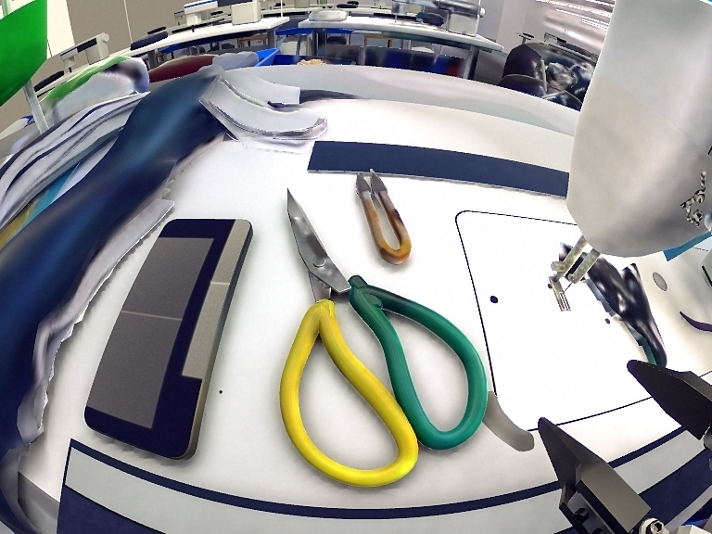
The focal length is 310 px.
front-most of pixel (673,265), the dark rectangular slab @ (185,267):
dark rectangular slab @ (185,267)
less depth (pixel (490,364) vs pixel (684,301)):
pixel (490,364)
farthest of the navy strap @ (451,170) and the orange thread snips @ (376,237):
navy strap
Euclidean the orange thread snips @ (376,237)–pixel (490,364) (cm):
10.6
